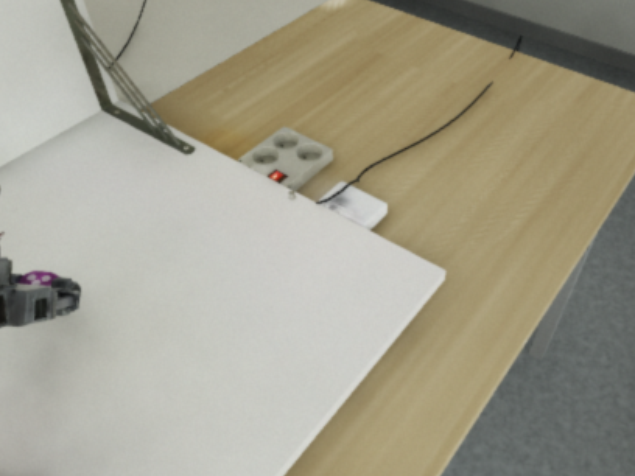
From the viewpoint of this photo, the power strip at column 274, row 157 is 889 millimetres away.
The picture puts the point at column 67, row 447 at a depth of 582 millimetres.
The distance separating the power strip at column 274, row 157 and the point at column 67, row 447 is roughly 474 millimetres.
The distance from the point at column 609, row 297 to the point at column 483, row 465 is 636 millimetres.
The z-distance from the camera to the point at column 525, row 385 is 1418 millimetres.
